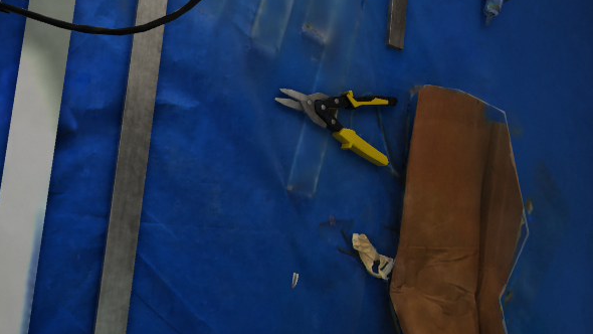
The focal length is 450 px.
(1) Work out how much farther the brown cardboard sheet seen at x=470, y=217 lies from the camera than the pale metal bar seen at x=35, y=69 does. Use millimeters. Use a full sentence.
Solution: The brown cardboard sheet seen at x=470, y=217 is more remote from the camera than the pale metal bar seen at x=35, y=69 by 357 mm.
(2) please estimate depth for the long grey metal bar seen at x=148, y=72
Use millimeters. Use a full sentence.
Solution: In this image, the depth of the long grey metal bar seen at x=148, y=72 is roughly 590 mm.
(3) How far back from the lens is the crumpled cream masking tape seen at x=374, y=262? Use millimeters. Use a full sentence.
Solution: The distance from the camera to the crumpled cream masking tape seen at x=374, y=262 is 806 mm.
